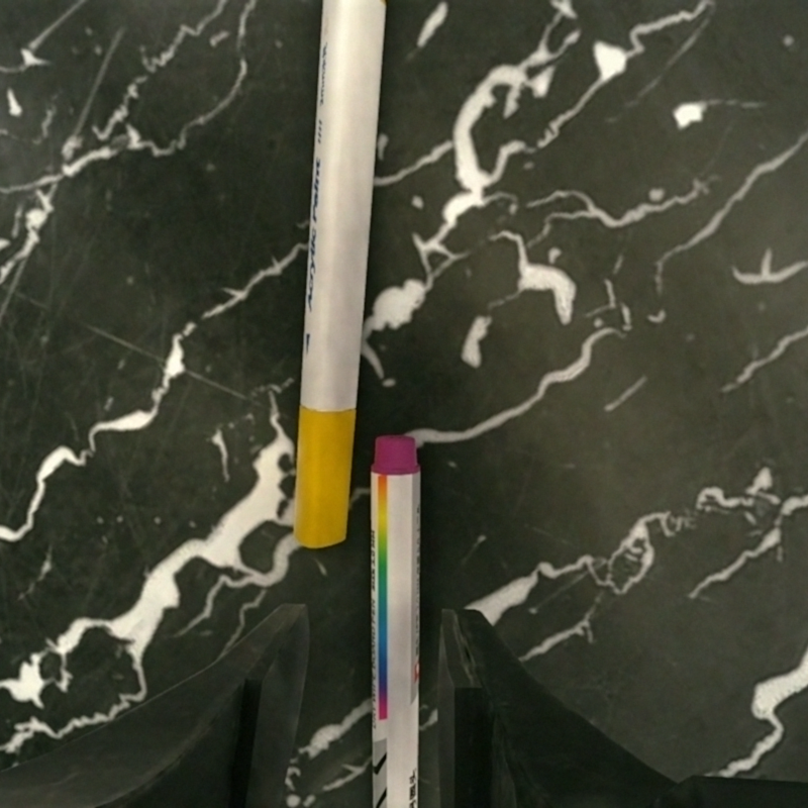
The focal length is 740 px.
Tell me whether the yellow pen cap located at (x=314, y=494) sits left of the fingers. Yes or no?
yes
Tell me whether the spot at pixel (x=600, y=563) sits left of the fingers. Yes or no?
no
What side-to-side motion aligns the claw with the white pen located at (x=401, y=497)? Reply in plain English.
For the white pen located at (x=401, y=497): 0.002 m right.
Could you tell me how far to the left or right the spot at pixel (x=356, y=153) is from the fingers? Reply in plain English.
Estimate: 0.008 m left.
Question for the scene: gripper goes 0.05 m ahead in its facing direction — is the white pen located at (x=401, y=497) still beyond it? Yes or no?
no
